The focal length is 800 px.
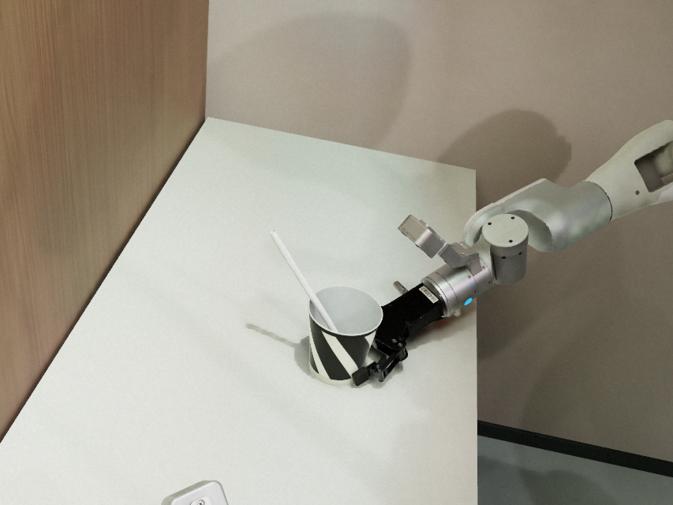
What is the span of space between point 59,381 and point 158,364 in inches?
4.39

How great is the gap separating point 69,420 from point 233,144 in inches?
26.11

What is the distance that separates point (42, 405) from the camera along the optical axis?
34.18 inches

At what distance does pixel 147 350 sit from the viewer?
95.8 cm

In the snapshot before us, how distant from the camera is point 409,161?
1.432 metres

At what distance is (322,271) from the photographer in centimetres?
113.4

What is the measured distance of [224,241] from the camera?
3.801 ft

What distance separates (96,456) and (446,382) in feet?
1.380

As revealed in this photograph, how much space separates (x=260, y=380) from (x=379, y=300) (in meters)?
0.231

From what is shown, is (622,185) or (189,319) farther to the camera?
(622,185)

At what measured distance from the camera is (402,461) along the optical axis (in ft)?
2.867

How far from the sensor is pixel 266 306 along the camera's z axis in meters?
1.054

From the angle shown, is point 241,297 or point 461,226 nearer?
point 241,297

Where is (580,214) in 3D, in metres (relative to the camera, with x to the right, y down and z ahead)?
(0.324, -0.051, 1.059)

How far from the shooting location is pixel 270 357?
0.977 m

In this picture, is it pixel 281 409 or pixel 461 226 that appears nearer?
pixel 281 409

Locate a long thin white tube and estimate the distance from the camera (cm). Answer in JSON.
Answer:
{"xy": [286, 255], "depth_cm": 89.8}

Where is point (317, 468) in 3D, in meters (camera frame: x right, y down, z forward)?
(-0.020, 0.231, 0.851)
